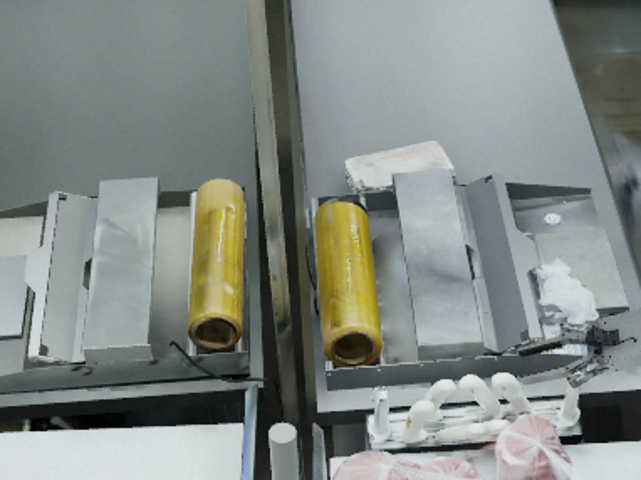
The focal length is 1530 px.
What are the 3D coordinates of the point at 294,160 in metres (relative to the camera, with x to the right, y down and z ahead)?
(-0.052, -0.159, 3.071)

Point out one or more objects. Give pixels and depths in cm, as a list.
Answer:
- yellow cling film roll (359,334): 265.1 cm

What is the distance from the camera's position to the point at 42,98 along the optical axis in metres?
3.444

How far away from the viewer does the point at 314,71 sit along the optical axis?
347.2 cm

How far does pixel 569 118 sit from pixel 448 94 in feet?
0.895

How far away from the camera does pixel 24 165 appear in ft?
10.696

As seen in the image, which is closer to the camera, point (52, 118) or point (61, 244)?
point (61, 244)

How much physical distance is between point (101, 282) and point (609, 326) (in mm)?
942

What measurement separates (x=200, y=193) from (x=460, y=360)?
25.03 inches

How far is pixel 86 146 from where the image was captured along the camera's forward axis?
3299 mm

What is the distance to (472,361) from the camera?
8.773 ft

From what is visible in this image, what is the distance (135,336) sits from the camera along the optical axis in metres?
2.700

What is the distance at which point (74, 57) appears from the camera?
3561 mm

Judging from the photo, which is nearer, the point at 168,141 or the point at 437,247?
the point at 437,247

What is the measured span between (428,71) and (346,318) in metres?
0.968

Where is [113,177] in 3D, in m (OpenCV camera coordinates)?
(-0.433, -0.131, 3.215)

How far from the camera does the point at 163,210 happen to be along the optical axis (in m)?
3.087
